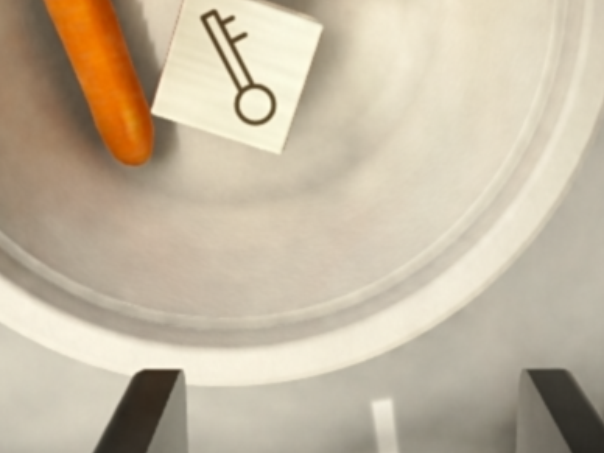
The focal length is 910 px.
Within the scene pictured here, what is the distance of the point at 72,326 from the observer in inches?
7.39

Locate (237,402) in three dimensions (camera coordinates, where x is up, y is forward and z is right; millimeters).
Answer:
(-49, 256, -18)

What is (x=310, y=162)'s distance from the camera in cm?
23.6

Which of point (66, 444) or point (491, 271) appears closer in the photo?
point (491, 271)

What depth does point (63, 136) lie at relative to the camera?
22.3 centimetres

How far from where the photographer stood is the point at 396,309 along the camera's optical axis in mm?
190

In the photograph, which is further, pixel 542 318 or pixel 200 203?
pixel 542 318

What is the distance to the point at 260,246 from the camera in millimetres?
219

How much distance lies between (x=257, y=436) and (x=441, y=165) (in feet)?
0.327

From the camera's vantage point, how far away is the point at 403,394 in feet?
0.845

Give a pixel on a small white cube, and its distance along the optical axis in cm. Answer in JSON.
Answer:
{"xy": [243, 44], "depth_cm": 19.7}

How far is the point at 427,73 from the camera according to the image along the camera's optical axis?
0.741 ft

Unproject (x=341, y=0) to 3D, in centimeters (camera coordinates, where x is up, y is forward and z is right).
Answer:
(5.6, 22.6, 1.0)

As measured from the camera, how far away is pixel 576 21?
0.179 meters

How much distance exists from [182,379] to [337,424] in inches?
5.87

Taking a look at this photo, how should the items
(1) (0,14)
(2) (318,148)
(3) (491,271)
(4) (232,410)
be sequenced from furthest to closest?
1. (4) (232,410)
2. (2) (318,148)
3. (1) (0,14)
4. (3) (491,271)

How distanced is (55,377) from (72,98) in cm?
7.7

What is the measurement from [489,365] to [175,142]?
10.7 cm
